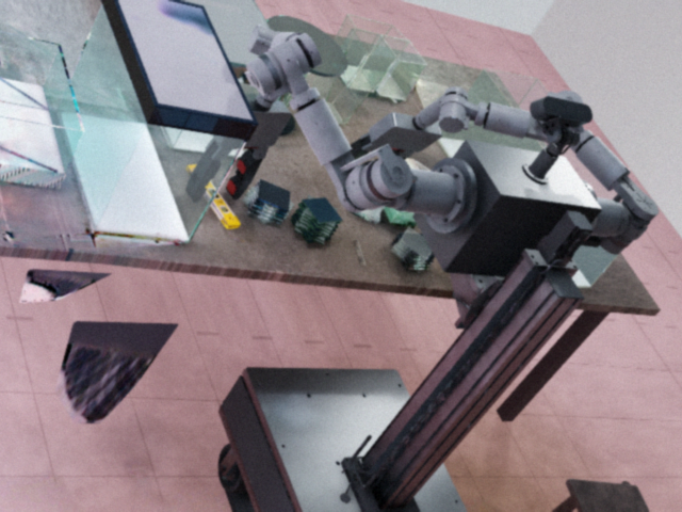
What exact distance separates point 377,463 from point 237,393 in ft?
1.461

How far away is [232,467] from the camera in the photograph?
10.261ft

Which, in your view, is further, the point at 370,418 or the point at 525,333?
the point at 370,418

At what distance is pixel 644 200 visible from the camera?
2.775 meters

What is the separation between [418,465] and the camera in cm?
273.0

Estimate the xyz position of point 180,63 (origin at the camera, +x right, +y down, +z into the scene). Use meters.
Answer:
(-0.359, -0.431, 2.533)

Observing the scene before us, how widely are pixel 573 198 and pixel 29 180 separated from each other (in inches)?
48.83

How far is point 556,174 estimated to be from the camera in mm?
2582

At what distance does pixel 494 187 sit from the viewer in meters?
2.400

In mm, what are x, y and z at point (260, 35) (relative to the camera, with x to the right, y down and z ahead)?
(-183, -502, 2572)

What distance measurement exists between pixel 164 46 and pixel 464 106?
2.617 feet

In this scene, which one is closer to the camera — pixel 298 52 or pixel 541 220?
pixel 298 52

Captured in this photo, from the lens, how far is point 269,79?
231.9 centimetres

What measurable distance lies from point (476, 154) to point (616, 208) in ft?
1.542

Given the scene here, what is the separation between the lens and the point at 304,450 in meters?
2.878

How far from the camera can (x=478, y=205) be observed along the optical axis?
2.437m

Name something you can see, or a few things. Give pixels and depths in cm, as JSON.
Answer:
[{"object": "yellow spirit level", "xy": [217, 205], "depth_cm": 286.1}, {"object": "large glass tank", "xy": [134, 159], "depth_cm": 246.3}, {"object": "small glass tank", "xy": [413, 64], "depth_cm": 370.5}]

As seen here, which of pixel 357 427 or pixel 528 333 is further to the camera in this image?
pixel 357 427
